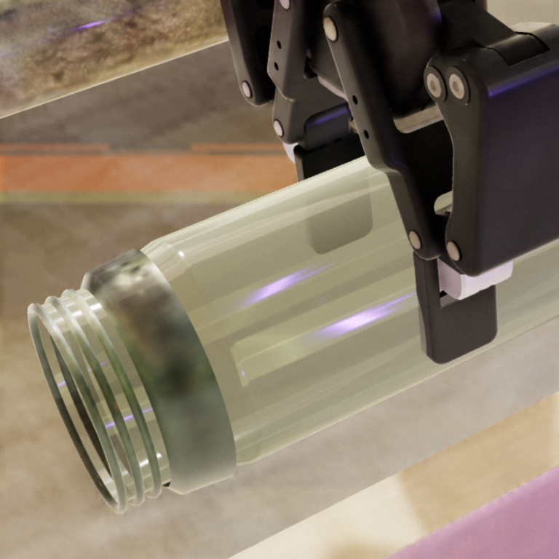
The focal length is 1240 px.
As far as I can tell, point (x=529, y=384) is sixteen inches from the camera.
Going straight from point (x=81, y=139) to point (x=529, y=384) covers ten inches.
The camera depth at point (x=118, y=505) is thirteen inches.
Along the camera's viewing axis, point (x=236, y=112) is twenty-three inches out.
Measured from the camera, the farther of point (x=81, y=139) and point (x=334, y=530) is point (x=81, y=139).
